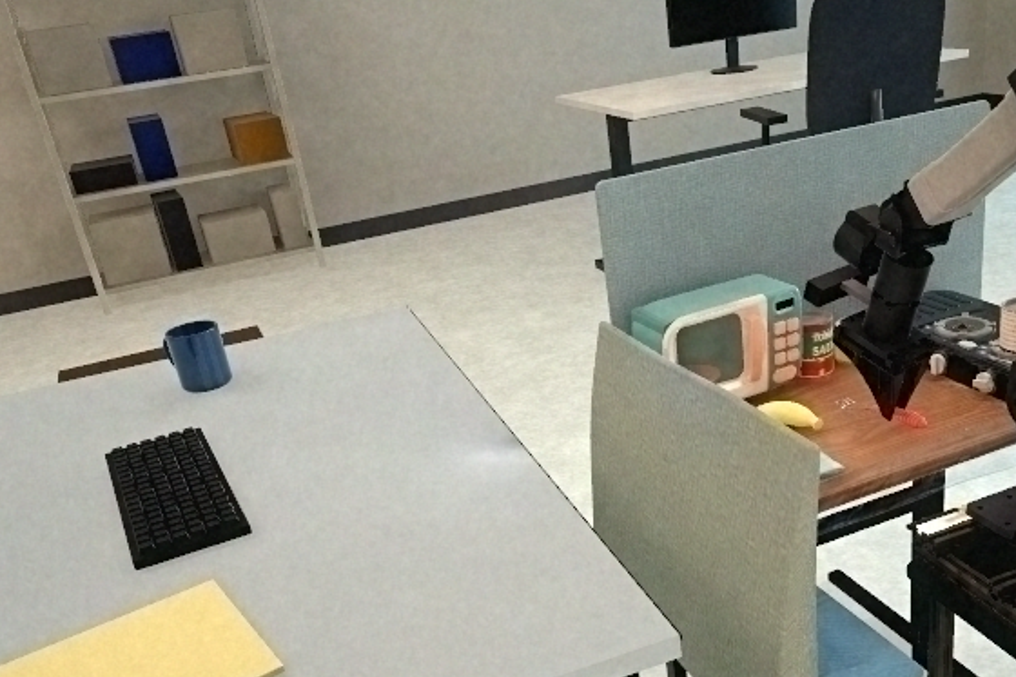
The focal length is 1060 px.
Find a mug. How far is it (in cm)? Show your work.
Pixel: (180, 343)
Endpoints: (172, 365), (224, 348)
Size in the image = √((224 - 172)² + (365 - 348)²) = 55 px
Physical size ≈ 8.4 cm
Depth = focal length · physical size / size in the image = 1060 · 8.4 / 55 = 161.9 cm
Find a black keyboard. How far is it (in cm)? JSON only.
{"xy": [160, 507], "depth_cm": 129.0}
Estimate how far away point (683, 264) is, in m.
1.501
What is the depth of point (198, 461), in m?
1.381
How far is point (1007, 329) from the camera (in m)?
1.399
